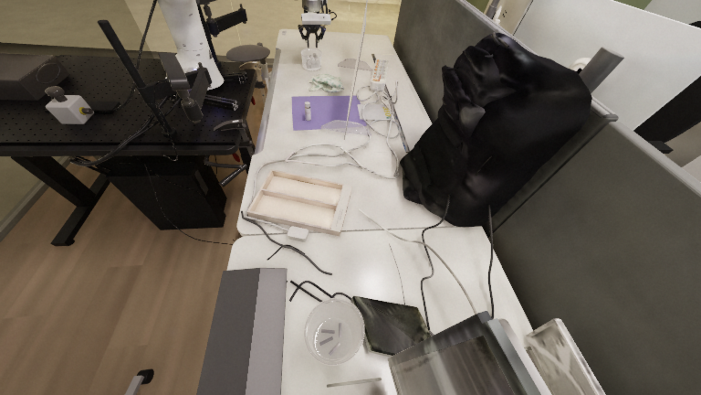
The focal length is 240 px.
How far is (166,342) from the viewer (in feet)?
3.655

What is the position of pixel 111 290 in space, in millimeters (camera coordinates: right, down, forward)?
(-1206, 468, 1228)

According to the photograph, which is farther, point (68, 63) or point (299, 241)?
point (68, 63)

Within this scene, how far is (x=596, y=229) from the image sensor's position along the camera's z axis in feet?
1.631

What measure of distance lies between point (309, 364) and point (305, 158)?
2.086 ft

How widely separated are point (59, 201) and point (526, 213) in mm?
2442

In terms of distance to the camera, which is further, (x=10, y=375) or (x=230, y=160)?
(x=230, y=160)

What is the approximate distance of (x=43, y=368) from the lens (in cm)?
102.3

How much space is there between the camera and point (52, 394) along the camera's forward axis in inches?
38.42

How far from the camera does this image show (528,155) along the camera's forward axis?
531mm

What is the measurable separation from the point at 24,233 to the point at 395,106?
2.163 metres

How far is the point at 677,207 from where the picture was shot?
382 mm

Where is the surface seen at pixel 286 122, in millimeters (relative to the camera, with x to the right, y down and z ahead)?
(-272, -314, 1026)

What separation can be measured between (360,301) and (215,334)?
31.2 cm

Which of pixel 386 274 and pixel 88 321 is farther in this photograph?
pixel 88 321

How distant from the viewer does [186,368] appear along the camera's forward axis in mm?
1063

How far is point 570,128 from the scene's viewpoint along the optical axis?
48.1 centimetres
